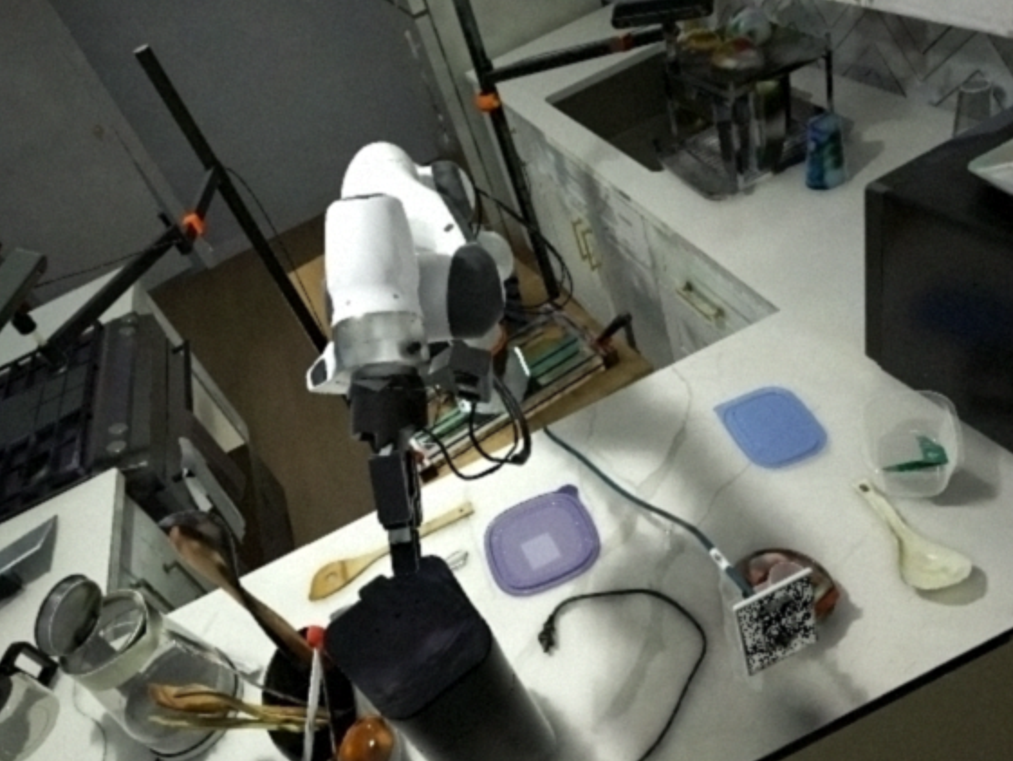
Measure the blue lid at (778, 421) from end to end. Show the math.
Real size ≈ 12.4 cm
Opposite edges: (738, 448), (803, 405)
Apparent size = √((803 - 738)² + (448 - 405)²) = 78 px
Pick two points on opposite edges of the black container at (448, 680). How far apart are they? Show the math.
Real size ≈ 12.8 cm
Opposite edges: (394, 726), (496, 641)
Apparent size = √((496 - 394)² + (726 - 641)²) = 133 px
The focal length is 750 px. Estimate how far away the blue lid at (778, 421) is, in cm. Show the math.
Depth = focal length × real size / apparent size = 750 × 12.4 / 78 = 119.2 cm
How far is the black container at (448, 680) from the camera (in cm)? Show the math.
Depth = focal length × real size / apparent size = 750 × 12.8 / 133 = 72.2 cm
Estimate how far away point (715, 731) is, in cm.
87.7
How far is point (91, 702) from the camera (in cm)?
122.3
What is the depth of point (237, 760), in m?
1.057
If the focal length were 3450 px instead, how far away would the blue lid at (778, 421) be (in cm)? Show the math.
Depth = focal length × real size / apparent size = 3450 × 12.4 / 78 = 548.5 cm
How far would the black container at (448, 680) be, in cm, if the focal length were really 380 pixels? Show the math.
Depth = focal length × real size / apparent size = 380 × 12.8 / 133 = 36.6 cm
